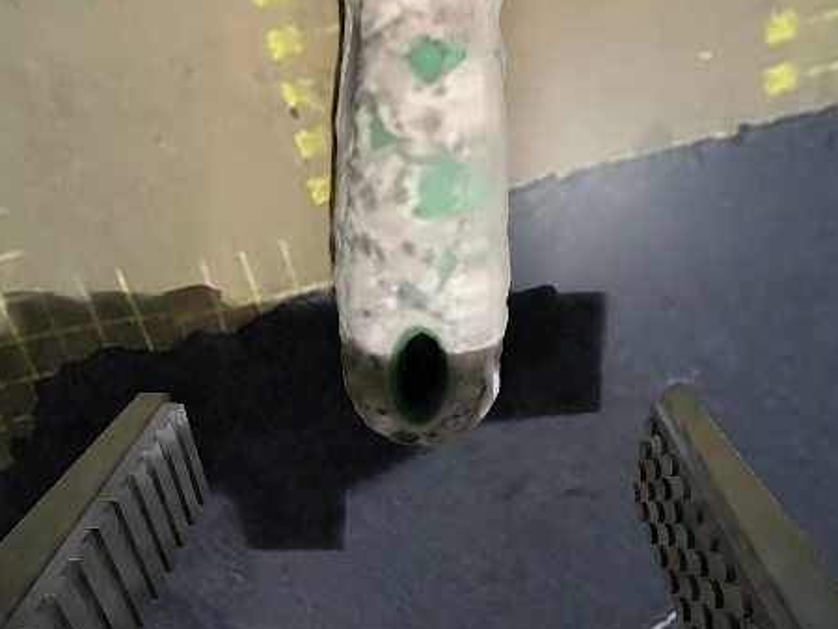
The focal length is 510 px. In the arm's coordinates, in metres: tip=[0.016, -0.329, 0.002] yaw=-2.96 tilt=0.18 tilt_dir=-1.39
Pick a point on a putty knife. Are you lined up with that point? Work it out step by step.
Putty knife: pixel (397, 4)
Where the gripper would land: (422, 363)
Gap right in the image: about -0.003 m
Gap up in the image: about 0.074 m
Image right, in the arm's axes = (cos(yaw), sin(yaw)) = (cos(-2.96), sin(-2.96)) = (-0.984, -0.181)
Image up, in the arm's axes = (-sin(yaw), cos(yaw)) = (0.181, -0.984)
Move = gap right * image right + gap up * image up = -0.003 * (-0.984, -0.181) + 0.074 * (0.181, -0.984) = (0.016, -0.072) m
New position = tip + move = (0.016, -0.329) + (0.016, -0.072) = (0.032, -0.401) m
Length of the move = sqrt(0.016^2 + (-0.072)^2) = 0.074 m
Lined up (within 0.02 m)? 0.074 >= 0.02, so no
